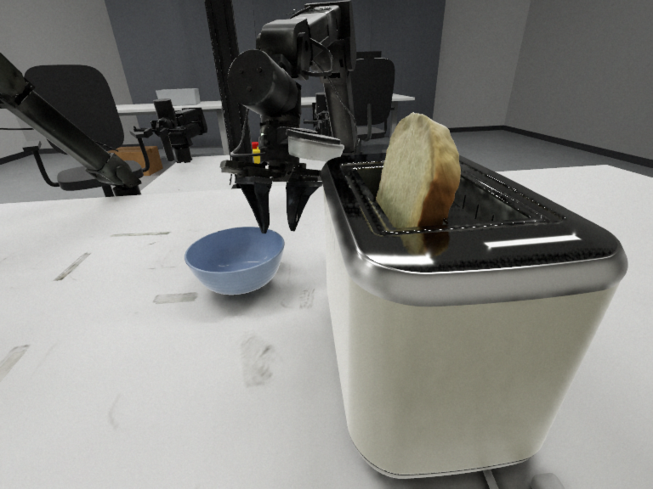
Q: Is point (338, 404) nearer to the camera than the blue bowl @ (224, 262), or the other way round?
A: point (338, 404)
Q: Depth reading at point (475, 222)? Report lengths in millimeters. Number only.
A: 200
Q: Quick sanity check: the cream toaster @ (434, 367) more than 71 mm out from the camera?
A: yes
